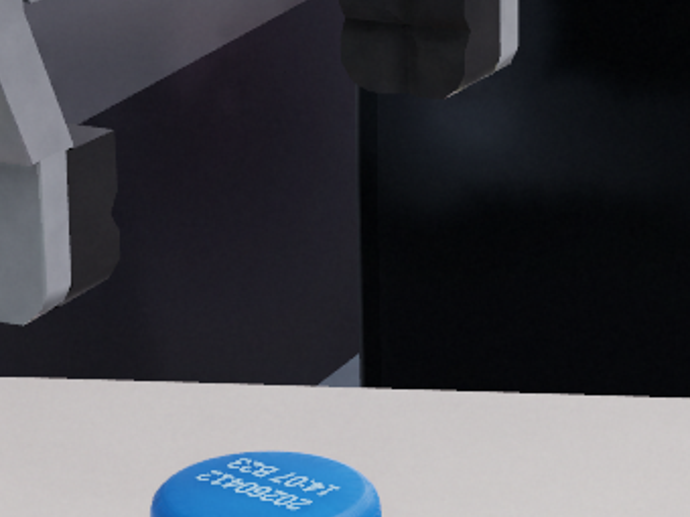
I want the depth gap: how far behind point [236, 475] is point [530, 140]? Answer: 5.7 ft.
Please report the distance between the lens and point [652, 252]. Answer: 7.1 ft.
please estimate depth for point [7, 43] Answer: 1.1 ft.
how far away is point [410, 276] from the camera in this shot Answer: 7.2 ft.
